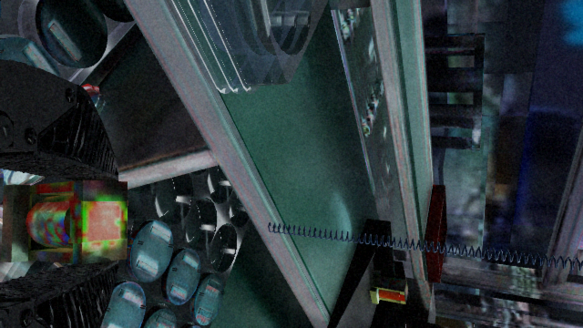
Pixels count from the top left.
Could you work out the distance between the transformer @ (102, 214) and the teal round disc @ (182, 284)?
1) 34.1 centimetres
2) 9.8 centimetres
3) 18.3 centimetres

1

Along the viewing direction, how far away is the transformer @ (102, 214)?
1) 9.4 centimetres
2) 17.9 centimetres

2

How distant is pixel (76, 206) from pixel (158, 251)?
1) 29.6 centimetres
2) 61.1 centimetres

1

I'm checking: pixel (147, 5) further than 37 centimetres from the camera?
1) Yes
2) No

2

Depth to pixel (158, 251), please.
1) 28.6 centimetres
2) 45.7 centimetres
3) 11.2 centimetres
4) 17.9 centimetres

2

what is distance of the teal round disc @ (182, 284) to the camera
1) 49.9 centimetres
2) 101.5 centimetres

1

Tell me: pixel (24, 190) or pixel (66, 172), which is nearer the camera?
1) pixel (24, 190)
2) pixel (66, 172)

2

